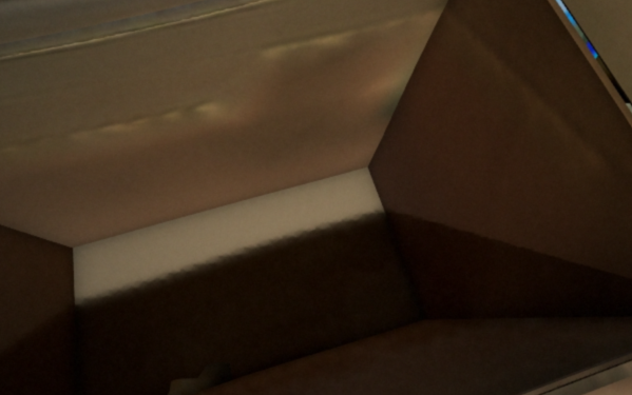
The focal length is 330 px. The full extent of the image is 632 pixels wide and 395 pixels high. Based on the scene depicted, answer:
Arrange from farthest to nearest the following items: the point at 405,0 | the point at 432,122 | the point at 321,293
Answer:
1. the point at 321,293
2. the point at 432,122
3. the point at 405,0

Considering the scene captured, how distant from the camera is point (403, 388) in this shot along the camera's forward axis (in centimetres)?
10.9

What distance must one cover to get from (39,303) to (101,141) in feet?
0.527

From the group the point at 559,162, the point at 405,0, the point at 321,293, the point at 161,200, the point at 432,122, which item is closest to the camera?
the point at 559,162

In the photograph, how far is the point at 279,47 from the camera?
152 millimetres

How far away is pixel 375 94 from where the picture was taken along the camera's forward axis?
0.216 meters

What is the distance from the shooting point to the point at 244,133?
0.211 meters

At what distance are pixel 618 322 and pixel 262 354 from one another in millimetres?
240

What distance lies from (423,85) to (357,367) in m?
0.161

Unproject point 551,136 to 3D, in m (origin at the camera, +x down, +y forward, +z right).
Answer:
(-0.023, 0.125, 0.087)

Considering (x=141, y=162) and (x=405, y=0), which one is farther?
(x=141, y=162)

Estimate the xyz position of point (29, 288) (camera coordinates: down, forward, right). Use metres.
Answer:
(0.067, 0.240, -0.213)

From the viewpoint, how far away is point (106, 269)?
29.8cm

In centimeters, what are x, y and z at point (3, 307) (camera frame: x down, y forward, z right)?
(7.3, 21.5, -20.8)

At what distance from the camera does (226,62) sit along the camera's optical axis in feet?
0.495

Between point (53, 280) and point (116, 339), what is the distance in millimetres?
71

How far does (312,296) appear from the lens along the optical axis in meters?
0.295

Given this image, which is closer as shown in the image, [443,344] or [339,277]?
[443,344]

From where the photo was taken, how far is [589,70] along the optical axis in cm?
10.6

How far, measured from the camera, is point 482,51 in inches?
5.78

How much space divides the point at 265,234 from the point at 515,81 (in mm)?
234

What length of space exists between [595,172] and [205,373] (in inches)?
11.34
